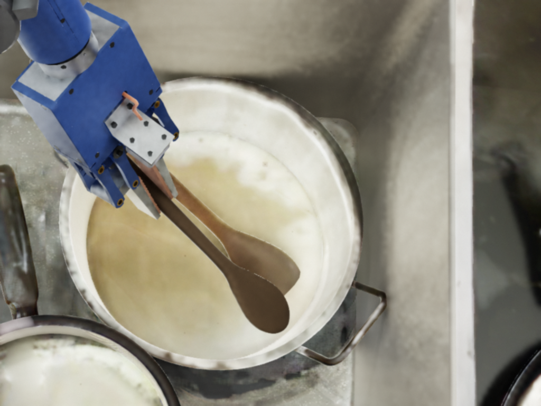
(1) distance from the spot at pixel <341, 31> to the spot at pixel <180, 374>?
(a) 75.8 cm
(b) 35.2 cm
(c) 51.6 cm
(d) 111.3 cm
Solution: b
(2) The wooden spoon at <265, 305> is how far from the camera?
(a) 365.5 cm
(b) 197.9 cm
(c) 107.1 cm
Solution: c
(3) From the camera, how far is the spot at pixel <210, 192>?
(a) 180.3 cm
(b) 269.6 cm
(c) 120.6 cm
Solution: c
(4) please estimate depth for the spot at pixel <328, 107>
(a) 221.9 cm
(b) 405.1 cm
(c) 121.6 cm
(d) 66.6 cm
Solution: c
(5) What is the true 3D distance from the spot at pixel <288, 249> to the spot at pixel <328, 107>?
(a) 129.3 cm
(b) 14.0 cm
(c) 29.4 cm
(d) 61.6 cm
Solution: b
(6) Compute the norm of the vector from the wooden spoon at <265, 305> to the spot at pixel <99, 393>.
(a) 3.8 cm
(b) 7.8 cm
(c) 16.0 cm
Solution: c
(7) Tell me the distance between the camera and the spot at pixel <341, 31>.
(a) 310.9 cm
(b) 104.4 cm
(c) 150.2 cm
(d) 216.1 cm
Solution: b
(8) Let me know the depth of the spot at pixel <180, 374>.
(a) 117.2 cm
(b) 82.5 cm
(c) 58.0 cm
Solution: a
